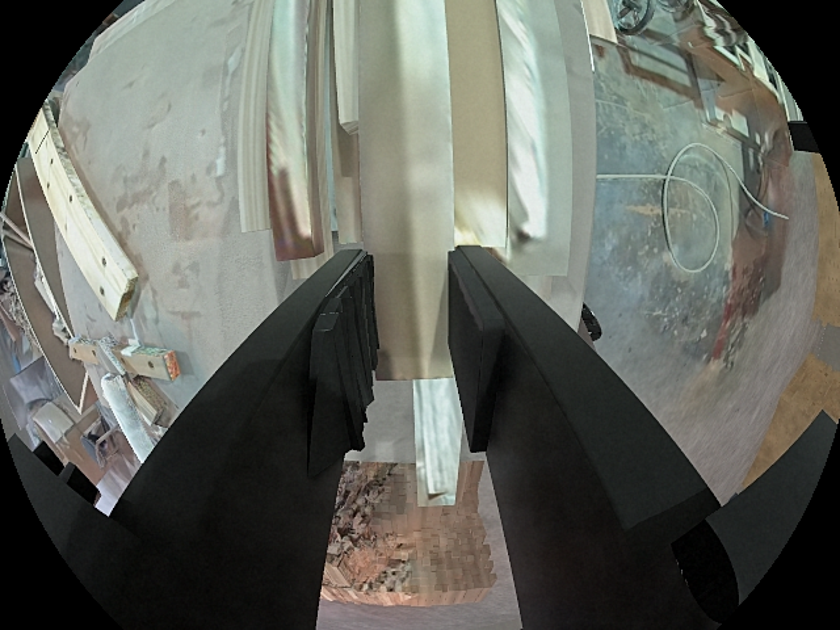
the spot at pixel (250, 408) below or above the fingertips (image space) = below
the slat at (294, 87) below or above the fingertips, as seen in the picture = above
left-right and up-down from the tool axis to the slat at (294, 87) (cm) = 5.4 left, 8.4 up
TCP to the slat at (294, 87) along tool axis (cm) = 5.7
